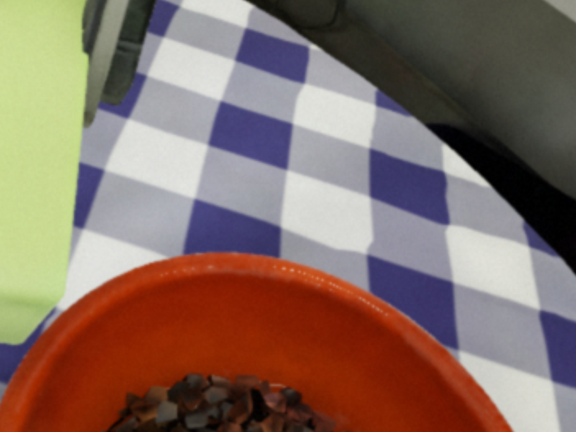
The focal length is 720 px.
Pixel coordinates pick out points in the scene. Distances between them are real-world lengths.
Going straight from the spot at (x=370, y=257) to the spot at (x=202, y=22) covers 19.1 centimetres.
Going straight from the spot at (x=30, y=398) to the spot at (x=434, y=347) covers 13.4 centimetres.
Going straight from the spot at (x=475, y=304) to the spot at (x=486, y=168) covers 76.2 centimetres.
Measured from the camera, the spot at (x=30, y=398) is 19.1 centimetres away.
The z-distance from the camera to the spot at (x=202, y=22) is 44.6 centimetres.
